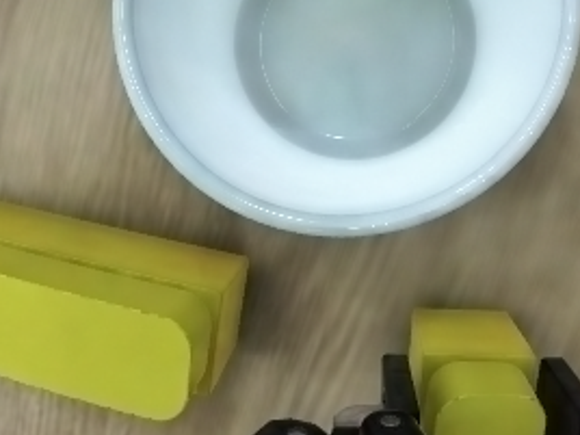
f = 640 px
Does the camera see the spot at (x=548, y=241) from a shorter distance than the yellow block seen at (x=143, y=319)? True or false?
False.
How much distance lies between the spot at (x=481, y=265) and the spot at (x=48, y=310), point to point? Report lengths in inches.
5.0 in.
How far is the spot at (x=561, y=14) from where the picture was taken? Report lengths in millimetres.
93 mm.
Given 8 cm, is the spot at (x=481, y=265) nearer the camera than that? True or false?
False.
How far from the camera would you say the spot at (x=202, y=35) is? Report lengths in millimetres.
144 mm.
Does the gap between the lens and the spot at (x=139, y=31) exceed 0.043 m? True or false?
True.
